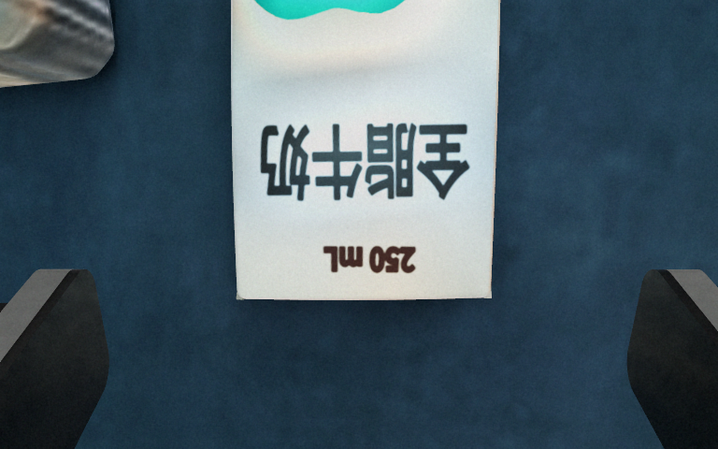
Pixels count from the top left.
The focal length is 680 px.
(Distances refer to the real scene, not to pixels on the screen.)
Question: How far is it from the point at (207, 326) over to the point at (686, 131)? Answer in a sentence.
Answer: In the real scene, the point at (207, 326) and the point at (686, 131) are separated by 6.2 in, point to point.

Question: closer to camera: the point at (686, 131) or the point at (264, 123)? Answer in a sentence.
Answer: Of the point at (686, 131) and the point at (264, 123), the shallower in depth is the point at (264, 123).

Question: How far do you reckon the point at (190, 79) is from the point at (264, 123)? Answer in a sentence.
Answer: The Euclidean distance from the point at (190, 79) to the point at (264, 123) measures 2.1 in.

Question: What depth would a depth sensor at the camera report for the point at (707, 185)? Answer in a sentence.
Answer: The photo places the point at (707, 185) at a depth of 8.1 in.

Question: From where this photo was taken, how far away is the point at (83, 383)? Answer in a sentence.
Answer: The camera sees the point at (83, 383) at a depth of 4.0 in.

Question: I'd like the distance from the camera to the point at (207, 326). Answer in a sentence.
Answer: In this image, the depth of the point at (207, 326) is roughly 8.4 in.

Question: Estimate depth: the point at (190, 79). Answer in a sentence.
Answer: From the lens, the point at (190, 79) is about 8.1 in away.

